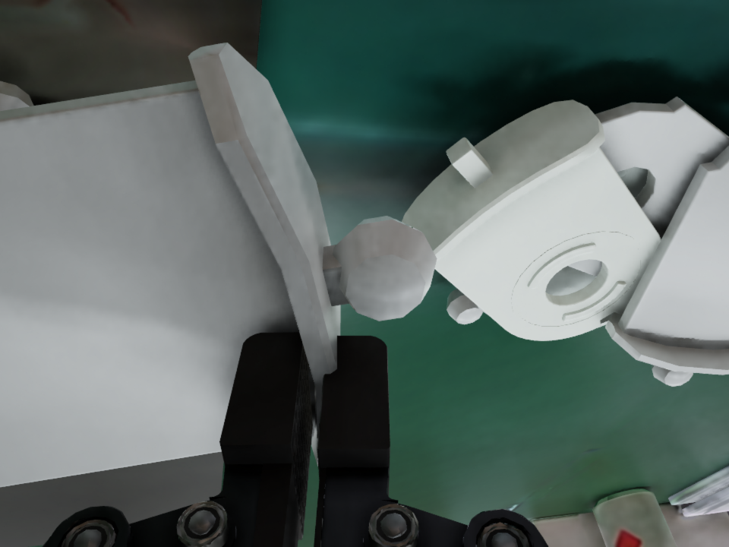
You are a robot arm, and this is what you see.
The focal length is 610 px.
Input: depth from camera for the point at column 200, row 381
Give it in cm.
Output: The point at column 200, row 381 sits about 8.5 cm away.
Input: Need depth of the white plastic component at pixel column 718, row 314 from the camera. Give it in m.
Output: About 0.196 m.
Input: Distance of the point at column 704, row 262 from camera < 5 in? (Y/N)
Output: N
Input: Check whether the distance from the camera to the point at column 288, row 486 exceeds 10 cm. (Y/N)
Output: N
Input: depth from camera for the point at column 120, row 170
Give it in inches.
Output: Depth: 2.7 in.
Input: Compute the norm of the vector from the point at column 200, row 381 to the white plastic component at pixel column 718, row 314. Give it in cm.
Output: roughly 17.6 cm
